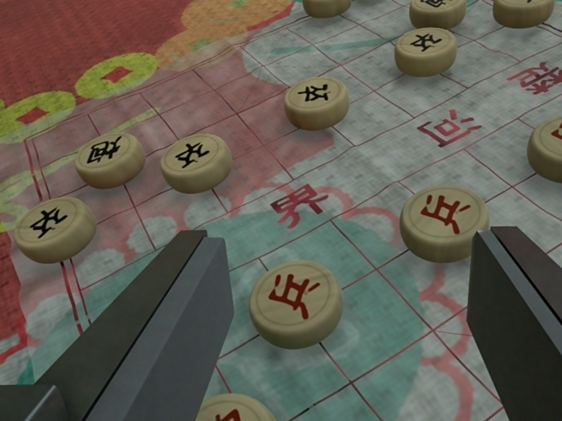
Prompt: Robot self-check: advance 10 centimetres in gripper direction; still short of the spot at pixel (407, 4)?
Response: yes

Prompt: What lateral and vertical jog brings the TCP onto the line toward the spot at pixel (69, 294)? [cm]
Response: 9.8 left, 4.9 down

Prompt: how far left-right is the spot at pixel (76, 204) relative to the hand
[cm]
Response: 10.2 left

Prompt: Tool frame: the spot at pixel (407, 4)'s up/down offset from the tool axis? [cm]
Response: 4.7 up

Prompt: Estimate depth: the spot at pixel (76, 204). [cm]
Response: 18.9

Prompt: Does the end effector need a leftward or rightward shift to align with the spot at pixel (407, 4)?
Response: right

Prompt: The spot at pixel (69, 294) — how far ahead of the fingertips along the approach axis? [cm]
Response: 8.3

